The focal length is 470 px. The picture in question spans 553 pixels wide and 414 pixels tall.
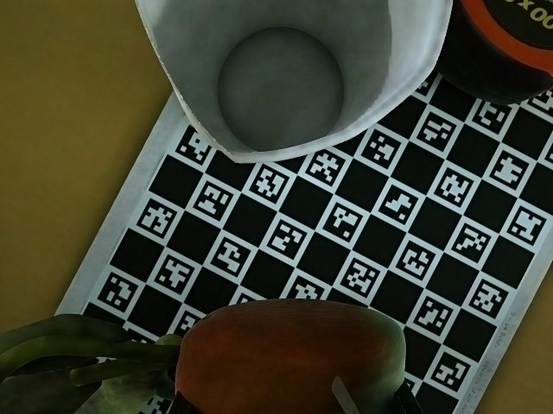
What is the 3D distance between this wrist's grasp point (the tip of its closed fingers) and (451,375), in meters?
0.094

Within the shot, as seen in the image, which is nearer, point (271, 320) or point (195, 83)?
point (271, 320)

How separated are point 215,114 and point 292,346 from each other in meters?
0.111

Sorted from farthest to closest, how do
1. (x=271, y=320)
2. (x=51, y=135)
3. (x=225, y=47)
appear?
(x=51, y=135)
(x=225, y=47)
(x=271, y=320)

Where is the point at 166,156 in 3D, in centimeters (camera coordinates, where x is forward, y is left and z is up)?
(22.6, 5.3, 2.4)

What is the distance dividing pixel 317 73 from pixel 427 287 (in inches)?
4.52

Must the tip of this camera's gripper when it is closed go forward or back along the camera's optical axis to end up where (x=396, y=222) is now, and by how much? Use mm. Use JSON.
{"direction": "forward", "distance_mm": 50}

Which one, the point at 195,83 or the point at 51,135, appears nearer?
the point at 195,83

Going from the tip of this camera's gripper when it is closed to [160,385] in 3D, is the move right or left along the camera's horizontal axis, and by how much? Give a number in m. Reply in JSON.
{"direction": "left", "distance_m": 0.057}

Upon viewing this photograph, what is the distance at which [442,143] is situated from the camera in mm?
228

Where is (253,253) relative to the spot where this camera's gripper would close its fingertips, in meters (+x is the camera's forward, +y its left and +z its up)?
(0.049, 0.017, 0.044)

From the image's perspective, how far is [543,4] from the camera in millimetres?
181

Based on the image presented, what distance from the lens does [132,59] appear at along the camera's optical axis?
23.2 centimetres

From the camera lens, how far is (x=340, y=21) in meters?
0.192

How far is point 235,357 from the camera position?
0.458 ft

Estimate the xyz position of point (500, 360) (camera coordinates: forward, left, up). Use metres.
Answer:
(0.228, -0.109, -0.074)

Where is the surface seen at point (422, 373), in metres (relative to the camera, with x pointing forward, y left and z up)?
(0.227, -0.070, -0.081)

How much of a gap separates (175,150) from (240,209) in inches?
1.65

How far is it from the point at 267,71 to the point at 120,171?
8.7 centimetres

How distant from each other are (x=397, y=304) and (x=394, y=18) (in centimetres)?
13.3

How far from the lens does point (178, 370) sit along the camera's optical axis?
15.7 centimetres

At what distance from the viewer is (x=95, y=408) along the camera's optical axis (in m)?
0.204

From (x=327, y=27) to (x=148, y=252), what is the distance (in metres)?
0.132

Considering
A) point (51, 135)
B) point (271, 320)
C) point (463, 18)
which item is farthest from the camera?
point (51, 135)

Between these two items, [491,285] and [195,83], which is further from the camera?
[491,285]

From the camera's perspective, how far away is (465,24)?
0.600 ft

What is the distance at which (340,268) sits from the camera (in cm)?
22.7
